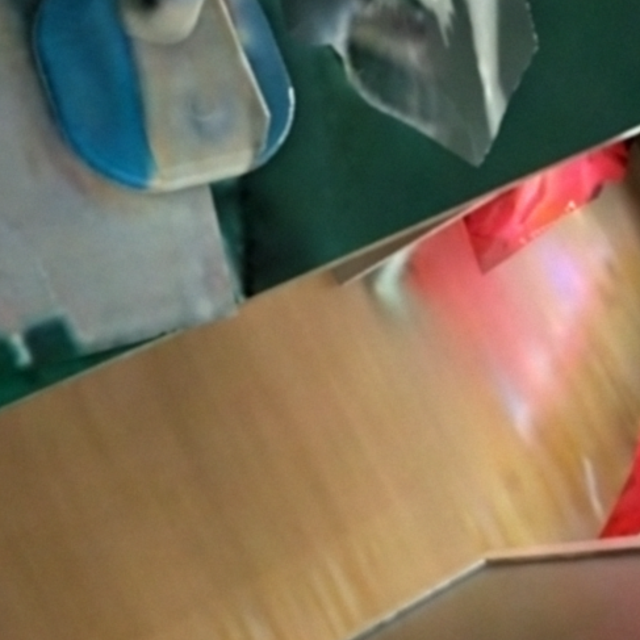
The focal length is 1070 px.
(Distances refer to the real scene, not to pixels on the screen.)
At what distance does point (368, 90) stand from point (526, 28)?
142mm

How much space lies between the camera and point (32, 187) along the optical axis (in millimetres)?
574

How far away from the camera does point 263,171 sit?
645 mm

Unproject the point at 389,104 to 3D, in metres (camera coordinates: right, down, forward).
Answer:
(0.042, -0.134, 0.676)

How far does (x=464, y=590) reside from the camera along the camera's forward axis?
1.26m

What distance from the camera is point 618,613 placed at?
961mm

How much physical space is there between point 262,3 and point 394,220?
160 mm

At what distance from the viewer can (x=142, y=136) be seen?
59.3 centimetres

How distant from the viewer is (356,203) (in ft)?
2.20

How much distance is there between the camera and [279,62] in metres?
0.65

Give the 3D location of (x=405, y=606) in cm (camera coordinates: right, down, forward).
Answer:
(9.8, 33.7, 128.0)

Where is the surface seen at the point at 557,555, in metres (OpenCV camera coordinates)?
(0.261, 0.261, 1.227)

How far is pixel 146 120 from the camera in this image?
0.59 metres

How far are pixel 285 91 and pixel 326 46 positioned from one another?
0.205 feet

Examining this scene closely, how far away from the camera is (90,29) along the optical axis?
0.59 metres

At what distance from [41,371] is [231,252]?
0.441 feet
